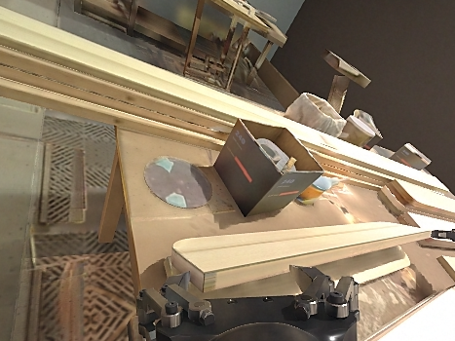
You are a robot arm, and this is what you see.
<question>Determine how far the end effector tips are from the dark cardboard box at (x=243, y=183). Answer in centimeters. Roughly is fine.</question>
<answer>22 cm</answer>
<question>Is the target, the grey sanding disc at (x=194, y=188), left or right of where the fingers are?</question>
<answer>left</answer>
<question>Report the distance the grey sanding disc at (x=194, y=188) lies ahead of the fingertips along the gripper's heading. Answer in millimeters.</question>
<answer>190 mm</answer>
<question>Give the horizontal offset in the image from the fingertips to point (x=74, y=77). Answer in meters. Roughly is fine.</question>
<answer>0.25 m to the left</answer>
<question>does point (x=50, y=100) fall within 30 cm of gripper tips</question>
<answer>nope</answer>
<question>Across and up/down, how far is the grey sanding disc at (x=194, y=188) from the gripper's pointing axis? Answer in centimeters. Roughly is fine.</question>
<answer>6 cm to the left / 8 cm up</answer>
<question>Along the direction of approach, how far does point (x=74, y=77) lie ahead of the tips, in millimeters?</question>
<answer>156 mm</answer>
